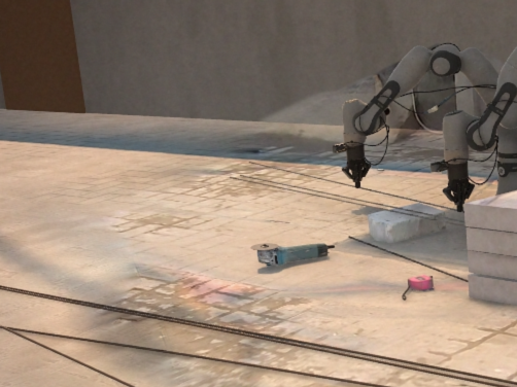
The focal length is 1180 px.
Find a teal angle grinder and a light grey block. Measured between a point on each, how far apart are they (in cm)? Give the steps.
Teal angle grinder: pixel (266, 252), depth ~ 412.3 cm
Light grey block: pixel (388, 223), depth ~ 430.5 cm
Offset across the image ~ 44.3 cm
Depth offset = 430.5 - 412.3 = 18.2 cm
Straight-line distance = sqrt(offset across the image**2 + depth offset**2) = sqrt(44.3**2 + 18.2**2) = 47.9 cm
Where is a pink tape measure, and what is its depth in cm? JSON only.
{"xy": [420, 282], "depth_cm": 374.2}
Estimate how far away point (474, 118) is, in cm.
419.7
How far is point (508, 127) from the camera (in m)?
4.57
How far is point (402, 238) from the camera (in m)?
4.34
